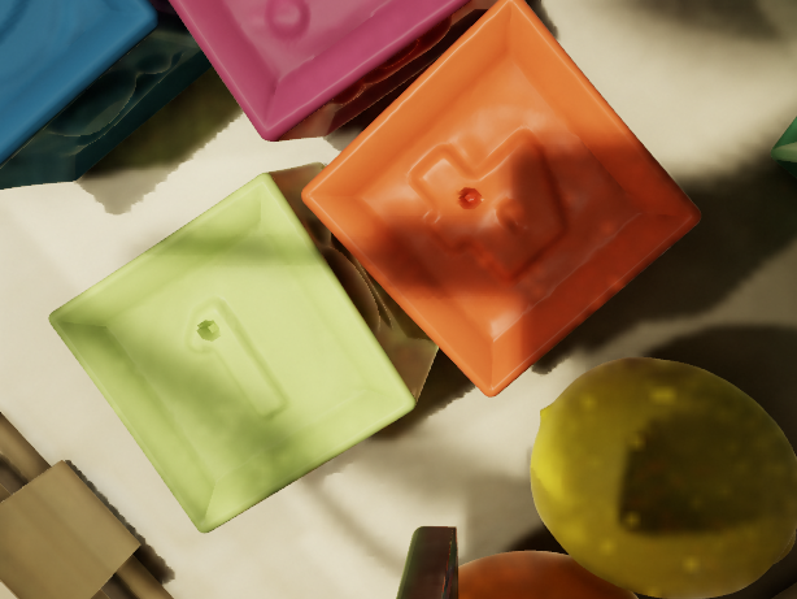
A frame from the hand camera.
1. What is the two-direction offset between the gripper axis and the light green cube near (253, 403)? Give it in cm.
8.4 centimetres left, then 1.9 centimetres up
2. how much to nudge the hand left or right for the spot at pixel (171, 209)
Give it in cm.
11.6 centimetres left
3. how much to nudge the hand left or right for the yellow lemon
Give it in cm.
0.6 centimetres right
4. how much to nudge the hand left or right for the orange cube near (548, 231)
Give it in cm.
2.6 centimetres left
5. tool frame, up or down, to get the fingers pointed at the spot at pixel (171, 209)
up
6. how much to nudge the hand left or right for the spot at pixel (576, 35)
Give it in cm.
1.8 centimetres left
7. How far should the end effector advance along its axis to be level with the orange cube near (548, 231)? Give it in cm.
2.5 centimetres
